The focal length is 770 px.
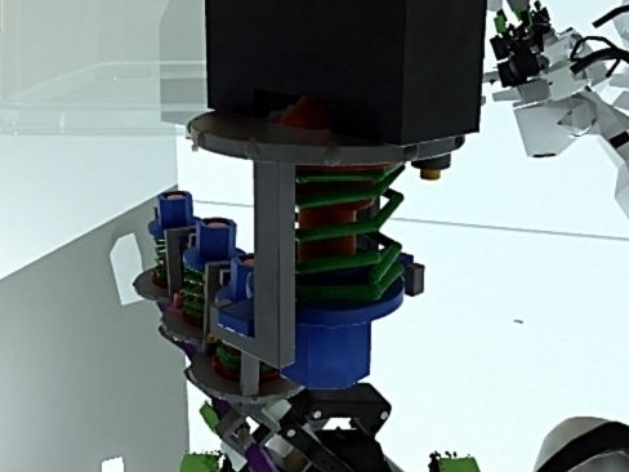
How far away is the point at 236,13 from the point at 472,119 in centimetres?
6.1

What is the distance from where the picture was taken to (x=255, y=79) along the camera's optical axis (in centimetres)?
17.8

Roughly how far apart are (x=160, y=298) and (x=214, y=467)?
1.208ft

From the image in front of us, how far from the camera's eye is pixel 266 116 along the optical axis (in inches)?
7.21

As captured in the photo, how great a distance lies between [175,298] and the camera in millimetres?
480

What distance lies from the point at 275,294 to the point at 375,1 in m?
0.063

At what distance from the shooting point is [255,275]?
165 mm

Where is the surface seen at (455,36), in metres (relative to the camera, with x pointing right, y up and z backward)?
(0.028, 0.040, -0.152)

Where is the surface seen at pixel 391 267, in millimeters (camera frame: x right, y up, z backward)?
(19, -7, -192)

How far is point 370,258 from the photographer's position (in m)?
0.176

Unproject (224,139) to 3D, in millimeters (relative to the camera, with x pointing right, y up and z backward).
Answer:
(-19, 20, -158)

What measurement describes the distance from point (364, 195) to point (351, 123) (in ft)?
0.067

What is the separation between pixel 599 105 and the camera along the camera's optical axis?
180.5 centimetres

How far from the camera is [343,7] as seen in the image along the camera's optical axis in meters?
0.152

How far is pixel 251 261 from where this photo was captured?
401 mm

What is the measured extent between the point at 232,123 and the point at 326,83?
27mm

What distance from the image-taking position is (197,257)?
457 mm

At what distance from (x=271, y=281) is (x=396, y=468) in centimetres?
39.0
